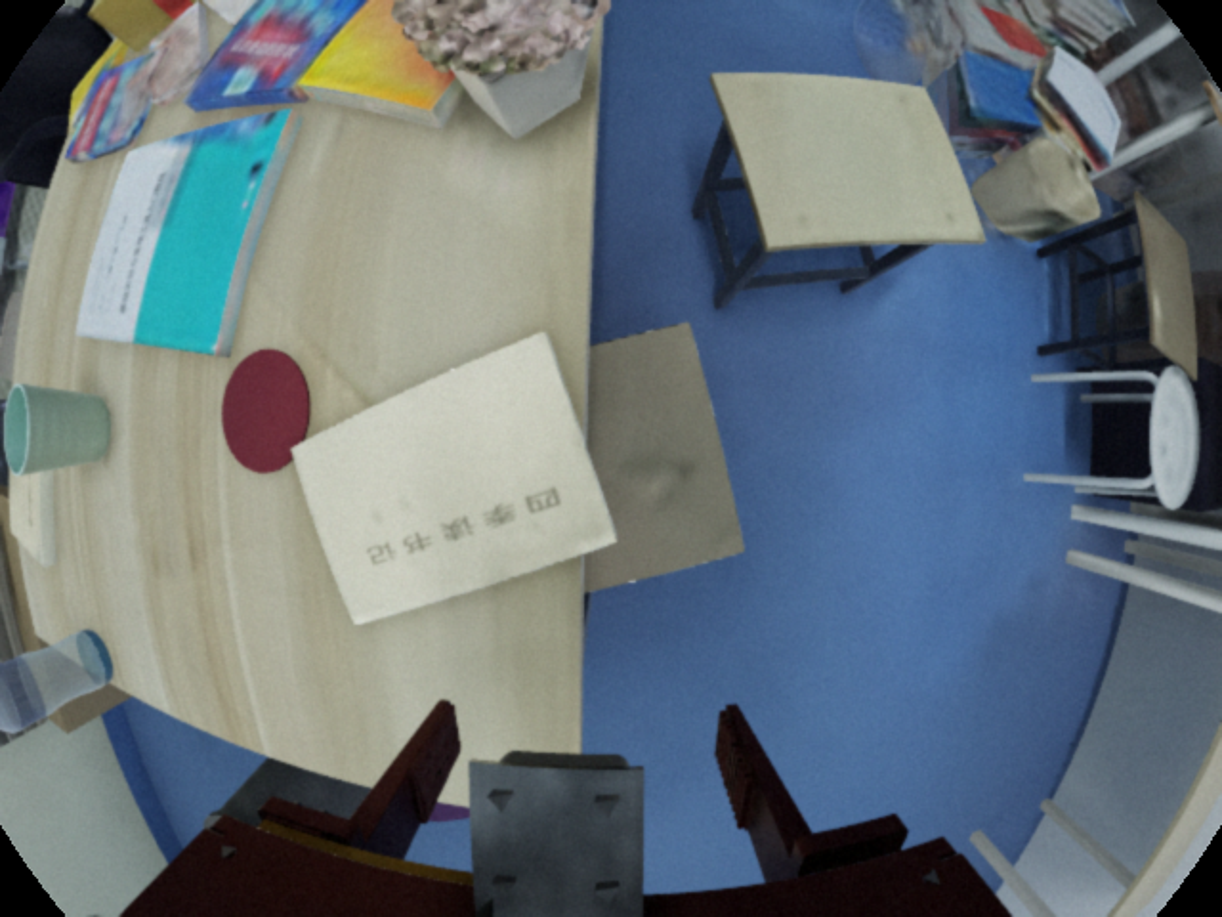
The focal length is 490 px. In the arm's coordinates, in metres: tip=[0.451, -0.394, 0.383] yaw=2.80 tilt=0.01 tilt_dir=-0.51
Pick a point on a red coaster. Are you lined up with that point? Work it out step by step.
Red coaster: pixel (258, 440)
Spot straight below the gripper: (606, 522)
Error right in the picture ≈ -0.243 m
Error up in the picture ≈ 0.105 m
Picture right, in the arm's axes = (cos(yaw), sin(yaw)) = (cos(2.80), sin(2.80)) = (-0.942, 0.335)
Picture up, in the arm's axes = (-sin(yaw), cos(yaw)) = (-0.335, -0.942)
Move = error right * picture right + error up * picture up = -0.243 * (-0.942, 0.335) + 0.105 * (-0.335, -0.942) = (0.194, -0.180) m
Goal = tip + move = (0.451, -0.394) + (0.194, -0.180) = (0.645, -0.574) m
Distance to move = sqrt(0.194^2 + (-0.180)^2) = 0.265 m
Lined up (within 0.02 m)? 0.265 >= 0.02, so no
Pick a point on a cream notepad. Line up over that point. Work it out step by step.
Cream notepad: pixel (461, 522)
Spot straight below the gripper: (606, 522)
Error right in the picture ≈ -0.080 m
Error up in the picture ≈ 0.054 m
Picture right, in the arm's axes = (cos(yaw), sin(yaw)) = (cos(2.80), sin(2.80)) = (-0.942, 0.335)
Picture up, in the arm's axes = (-sin(yaw), cos(yaw)) = (-0.335, -0.942)
Move = error right * picture right + error up * picture up = -0.080 * (-0.942, 0.335) + 0.054 * (-0.335, -0.942) = (0.057, -0.078) m
Goal = tip + move = (0.451, -0.394) + (0.057, -0.078) = (0.508, -0.472) m
Distance to move = sqrt(0.057^2 + (-0.078)^2) = 0.097 m
Lined up before moving (within 0.02 m)? 0.097 >= 0.02, so no
